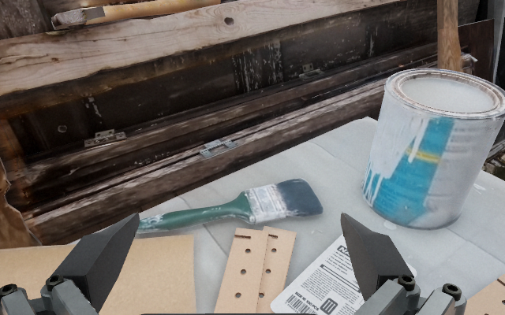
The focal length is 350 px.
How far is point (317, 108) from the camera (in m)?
0.917
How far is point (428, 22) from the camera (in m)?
1.186
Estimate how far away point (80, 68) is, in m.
0.605
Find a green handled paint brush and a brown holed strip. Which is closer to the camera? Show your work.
Green handled paint brush: at (255, 209), depth ≈ 37.0 cm
Brown holed strip: at (239, 284), depth ≈ 30.3 cm
Comparison: 30.3 < 37.0
Answer: brown holed strip
